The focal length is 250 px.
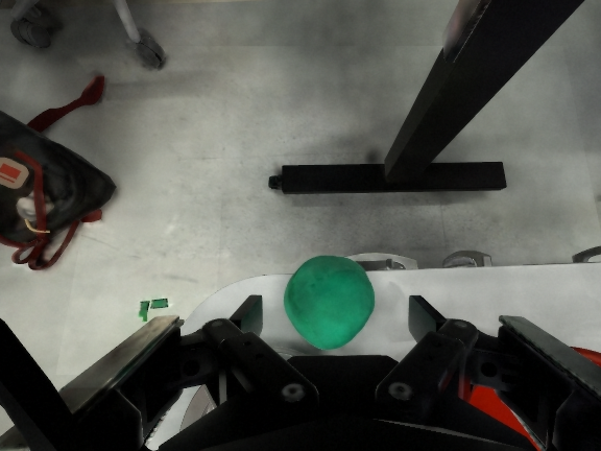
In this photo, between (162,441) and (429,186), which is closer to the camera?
(162,441)

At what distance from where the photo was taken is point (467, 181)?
0.574 meters

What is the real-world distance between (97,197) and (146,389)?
76.6 centimetres

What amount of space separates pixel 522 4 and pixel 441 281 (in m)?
0.250

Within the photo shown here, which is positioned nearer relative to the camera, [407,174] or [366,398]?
[366,398]

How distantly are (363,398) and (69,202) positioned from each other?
0.884 meters

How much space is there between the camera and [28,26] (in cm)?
81.9

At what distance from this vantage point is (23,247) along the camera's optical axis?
0.713 metres

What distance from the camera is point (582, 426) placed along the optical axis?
0.047 meters

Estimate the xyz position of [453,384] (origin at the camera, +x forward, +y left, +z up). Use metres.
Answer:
(0.075, -0.050, -0.051)

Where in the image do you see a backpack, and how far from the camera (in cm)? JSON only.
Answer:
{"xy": [2, 153], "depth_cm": 65.1}

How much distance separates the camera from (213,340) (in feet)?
0.312

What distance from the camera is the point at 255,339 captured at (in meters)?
0.085

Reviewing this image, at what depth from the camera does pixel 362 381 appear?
0.070 metres

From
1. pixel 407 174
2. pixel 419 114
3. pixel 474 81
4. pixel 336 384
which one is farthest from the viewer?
pixel 407 174

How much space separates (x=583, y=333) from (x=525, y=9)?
0.285 meters

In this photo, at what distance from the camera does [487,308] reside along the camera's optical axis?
0.197 meters

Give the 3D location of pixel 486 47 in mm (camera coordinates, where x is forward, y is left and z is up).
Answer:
(236, -195, 183)
